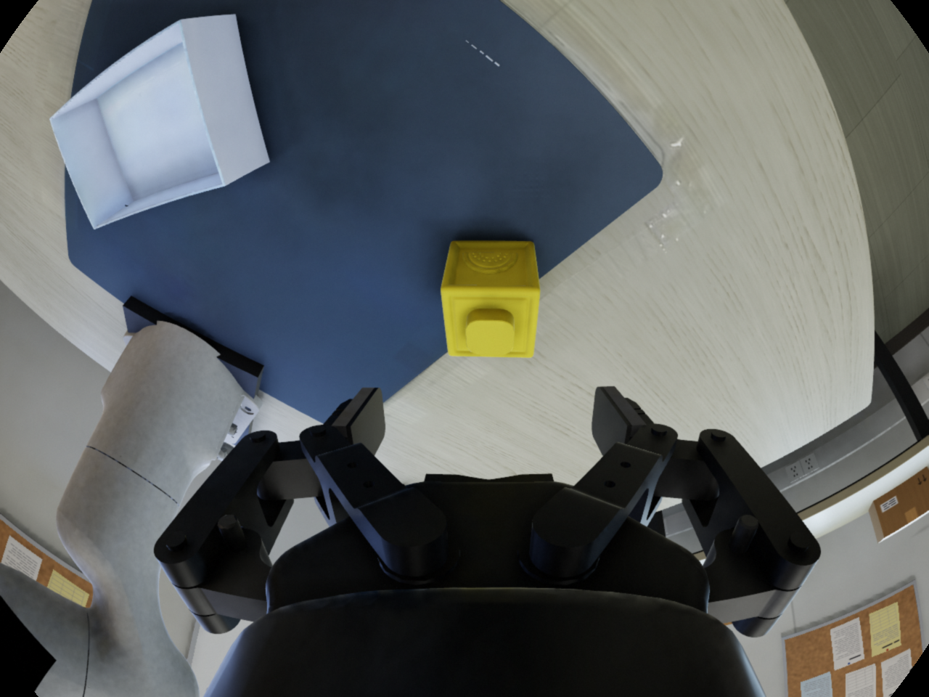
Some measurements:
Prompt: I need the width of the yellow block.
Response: around 5.1 centimetres

